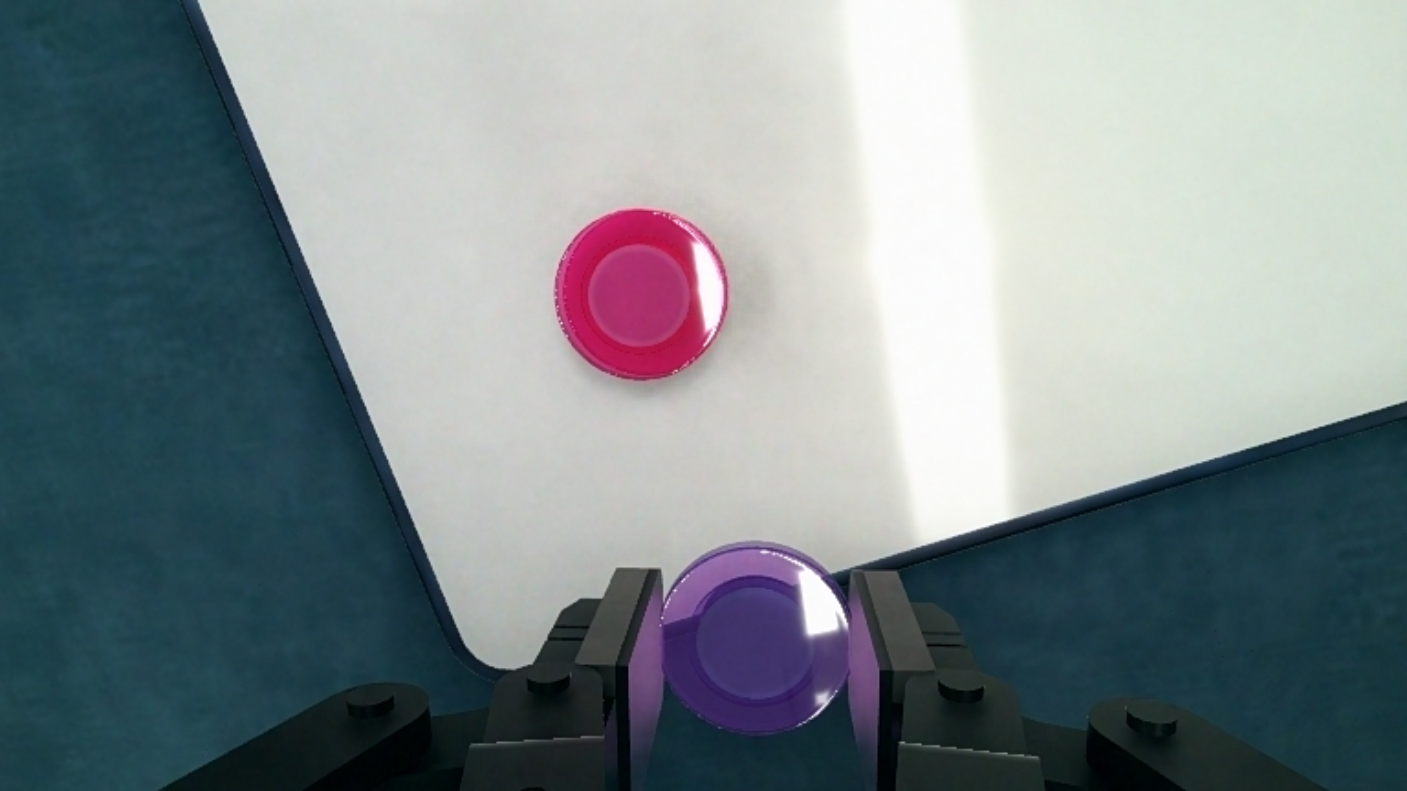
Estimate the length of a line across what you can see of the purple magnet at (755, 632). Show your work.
Physical size ≈ 3.1 cm
Opposite edges: (755, 540), (755, 735)
Apparent size = 735 − 540 = 195 px
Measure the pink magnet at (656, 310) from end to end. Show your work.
Physical size ≈ 3.0 cm
Opposite edges: (579, 233), (700, 354)
Apparent size = √((700 − 579)² + (354 − 233)²) = 171 px
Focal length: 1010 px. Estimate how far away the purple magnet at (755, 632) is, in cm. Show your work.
Distance = focal length × physical size / apparent size = 1010 × 3.1 / 195 = 16.1 cm
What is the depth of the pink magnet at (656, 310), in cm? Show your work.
Distance = focal length × physical size / apparent size = 1010 × 3.0 / 171 = 17.7 cm
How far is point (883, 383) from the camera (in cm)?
19.2
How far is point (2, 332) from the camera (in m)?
0.206
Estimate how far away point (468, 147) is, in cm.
18.8
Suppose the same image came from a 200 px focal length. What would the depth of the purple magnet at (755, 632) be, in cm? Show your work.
Distance = focal length × physical size / apparent size = 200 × 3.1 / 195 = 3.2 cm
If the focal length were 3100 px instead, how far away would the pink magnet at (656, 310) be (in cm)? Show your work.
Distance = focal length × physical size / apparent size = 3100 × 3.0 / 171 = 54.4 cm
